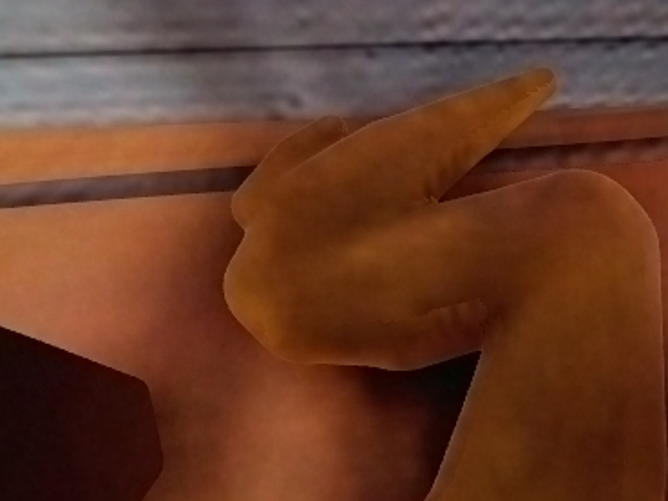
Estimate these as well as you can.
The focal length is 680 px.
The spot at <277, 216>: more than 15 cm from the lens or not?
No.
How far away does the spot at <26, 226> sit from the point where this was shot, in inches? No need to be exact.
That's 4 in.
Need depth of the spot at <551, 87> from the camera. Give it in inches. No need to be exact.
Roughly 3 in from the viewpoint.
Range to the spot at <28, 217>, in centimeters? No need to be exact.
Its depth is about 11 cm.
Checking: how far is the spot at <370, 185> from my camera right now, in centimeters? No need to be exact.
Around 8 cm.
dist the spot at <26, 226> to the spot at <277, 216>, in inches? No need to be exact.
Estimated: 2 in.
